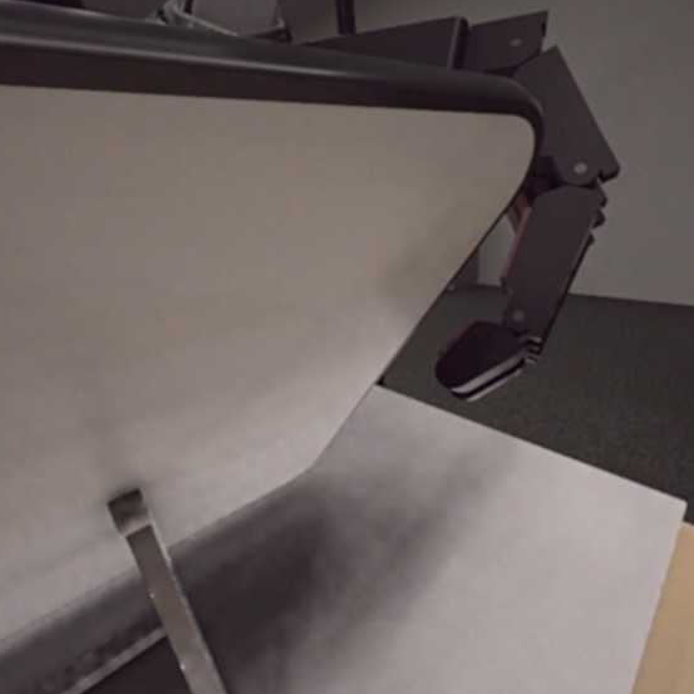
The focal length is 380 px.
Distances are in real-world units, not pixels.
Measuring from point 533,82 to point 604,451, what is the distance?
4.876 feet

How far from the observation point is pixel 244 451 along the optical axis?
0.169m

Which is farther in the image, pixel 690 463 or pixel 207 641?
pixel 690 463

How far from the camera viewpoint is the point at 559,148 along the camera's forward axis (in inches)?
5.46

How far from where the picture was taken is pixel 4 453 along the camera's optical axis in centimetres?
7.8

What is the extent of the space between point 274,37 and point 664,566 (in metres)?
0.350

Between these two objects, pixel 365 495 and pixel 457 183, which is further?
pixel 365 495

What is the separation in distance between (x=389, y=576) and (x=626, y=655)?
130mm

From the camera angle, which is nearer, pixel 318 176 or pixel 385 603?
pixel 318 176

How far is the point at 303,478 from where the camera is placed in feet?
1.112

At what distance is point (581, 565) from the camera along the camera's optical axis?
0.230 meters

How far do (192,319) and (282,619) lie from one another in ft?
0.740

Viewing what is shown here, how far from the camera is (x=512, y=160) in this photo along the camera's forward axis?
9.1 cm

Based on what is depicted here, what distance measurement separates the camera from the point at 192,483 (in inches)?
6.55

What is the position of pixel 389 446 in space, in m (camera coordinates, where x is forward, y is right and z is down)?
(0.367, 0.043, 0.098)

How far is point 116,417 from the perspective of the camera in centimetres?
9.0

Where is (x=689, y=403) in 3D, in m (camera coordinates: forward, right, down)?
(1.477, 1.406, 0.233)

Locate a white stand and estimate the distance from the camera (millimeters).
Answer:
(134, 521), 128 millimeters
